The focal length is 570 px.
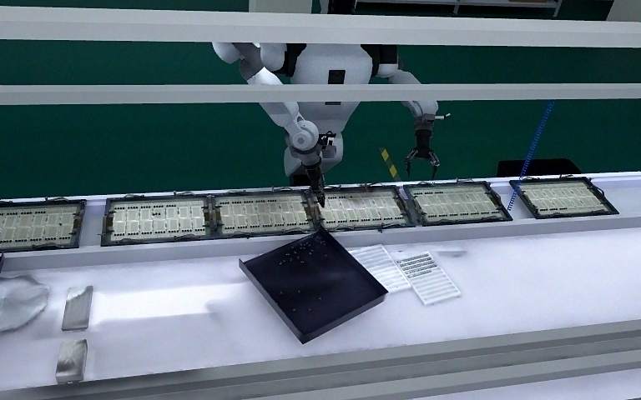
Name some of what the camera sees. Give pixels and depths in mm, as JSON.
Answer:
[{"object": "shallow black parts bin", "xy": [340, 278], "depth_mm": 1829}, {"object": "solder pallet", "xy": [78, 223], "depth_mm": 1896}, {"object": "white ribbed tray", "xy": [430, 281], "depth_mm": 1949}, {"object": "grey block", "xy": [68, 371], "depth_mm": 1507}, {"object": "pale rectangular panel", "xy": [353, 220], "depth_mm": 2071}, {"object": "circuit board panel", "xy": [463, 213], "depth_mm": 2167}]

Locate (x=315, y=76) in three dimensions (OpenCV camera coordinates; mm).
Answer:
(-16, -440, 2012)

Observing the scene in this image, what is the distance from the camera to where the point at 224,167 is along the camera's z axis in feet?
11.434

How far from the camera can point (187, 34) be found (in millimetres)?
1575

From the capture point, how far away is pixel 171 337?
166.7 cm

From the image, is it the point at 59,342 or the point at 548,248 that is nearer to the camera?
the point at 59,342

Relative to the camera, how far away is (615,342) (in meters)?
1.825

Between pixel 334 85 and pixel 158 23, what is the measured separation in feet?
1.791

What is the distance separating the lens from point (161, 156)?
11.502ft

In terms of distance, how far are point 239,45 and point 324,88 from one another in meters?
0.456

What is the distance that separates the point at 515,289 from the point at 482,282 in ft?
0.370

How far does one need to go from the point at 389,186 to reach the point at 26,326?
1350 millimetres

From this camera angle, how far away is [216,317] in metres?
1.741

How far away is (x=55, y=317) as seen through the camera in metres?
1.679

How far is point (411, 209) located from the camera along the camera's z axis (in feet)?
7.375

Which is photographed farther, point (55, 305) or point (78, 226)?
point (78, 226)

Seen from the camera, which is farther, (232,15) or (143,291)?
(143,291)

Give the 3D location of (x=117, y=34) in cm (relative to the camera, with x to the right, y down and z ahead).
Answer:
(-55.1, -44.9, 153.6)
